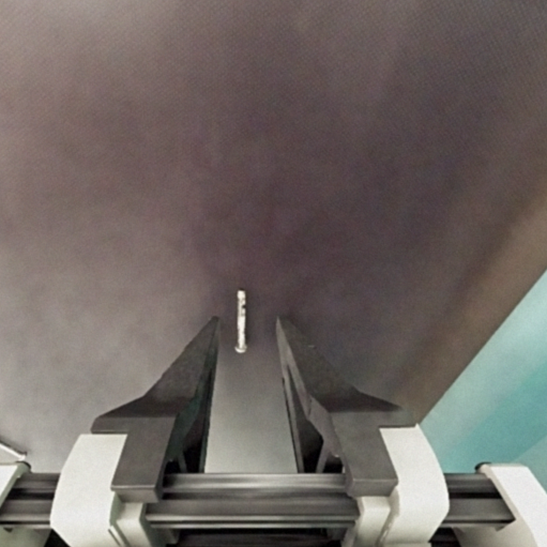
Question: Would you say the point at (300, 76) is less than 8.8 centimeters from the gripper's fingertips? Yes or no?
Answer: no

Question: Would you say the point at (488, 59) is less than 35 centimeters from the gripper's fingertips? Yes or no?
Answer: yes

